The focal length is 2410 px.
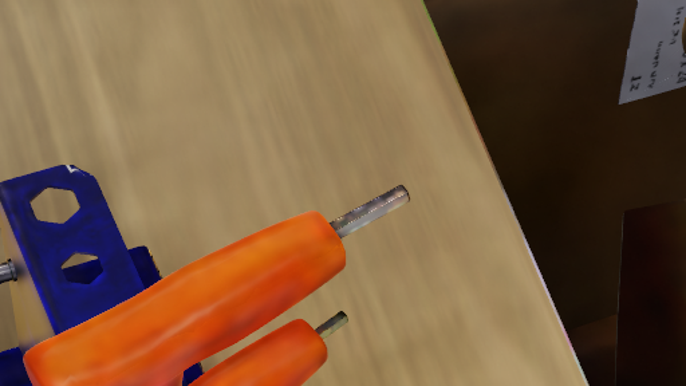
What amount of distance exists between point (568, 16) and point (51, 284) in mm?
670

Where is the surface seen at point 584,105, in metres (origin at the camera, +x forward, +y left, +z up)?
(1.316, -0.132, 0.048)

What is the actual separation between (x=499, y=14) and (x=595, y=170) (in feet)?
0.642

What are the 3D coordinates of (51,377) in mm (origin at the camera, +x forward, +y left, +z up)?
(505, 61, -39)

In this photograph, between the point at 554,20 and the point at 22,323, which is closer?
the point at 22,323

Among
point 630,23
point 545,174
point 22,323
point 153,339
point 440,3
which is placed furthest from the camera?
point 545,174

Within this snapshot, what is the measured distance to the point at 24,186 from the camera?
24.55 inches

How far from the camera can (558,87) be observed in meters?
1.290

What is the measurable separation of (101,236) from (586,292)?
0.908 m

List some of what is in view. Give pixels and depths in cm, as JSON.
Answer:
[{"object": "orange-handled hex key", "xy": [119, 351], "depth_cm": 50.9}]

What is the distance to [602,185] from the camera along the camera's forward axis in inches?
54.98

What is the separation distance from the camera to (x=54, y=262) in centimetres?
61.0

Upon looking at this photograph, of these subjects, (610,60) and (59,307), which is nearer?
(59,307)

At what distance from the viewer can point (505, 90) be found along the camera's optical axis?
4.176 feet

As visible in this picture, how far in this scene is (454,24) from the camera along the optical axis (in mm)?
1204

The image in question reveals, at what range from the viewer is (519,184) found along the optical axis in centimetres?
135.8

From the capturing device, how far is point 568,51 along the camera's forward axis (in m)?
1.265
